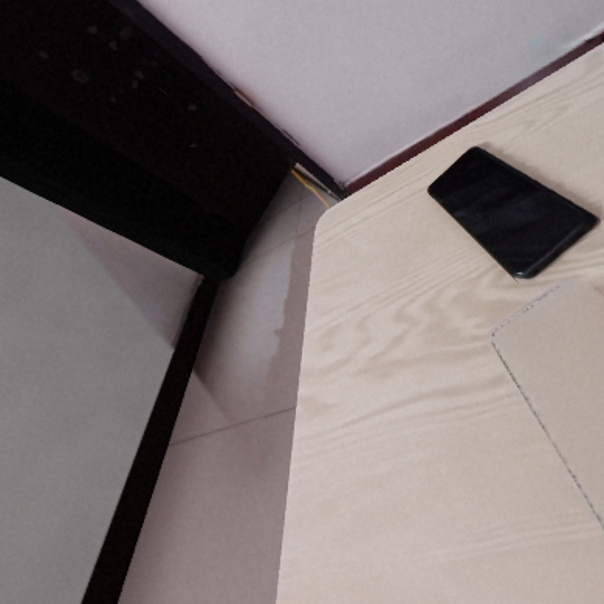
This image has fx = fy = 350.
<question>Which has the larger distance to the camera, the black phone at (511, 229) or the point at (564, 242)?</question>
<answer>The black phone at (511, 229)</answer>
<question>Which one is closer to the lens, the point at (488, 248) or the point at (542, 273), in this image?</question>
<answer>The point at (542, 273)</answer>
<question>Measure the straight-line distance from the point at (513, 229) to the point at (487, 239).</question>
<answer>25 mm</answer>
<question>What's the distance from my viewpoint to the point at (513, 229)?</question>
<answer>233 mm</answer>
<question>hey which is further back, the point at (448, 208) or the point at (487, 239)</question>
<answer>The point at (448, 208)</answer>
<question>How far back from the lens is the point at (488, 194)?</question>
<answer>264 mm</answer>
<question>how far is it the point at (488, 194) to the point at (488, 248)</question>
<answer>62 mm</answer>
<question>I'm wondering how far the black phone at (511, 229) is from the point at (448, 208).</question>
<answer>78 mm</answer>
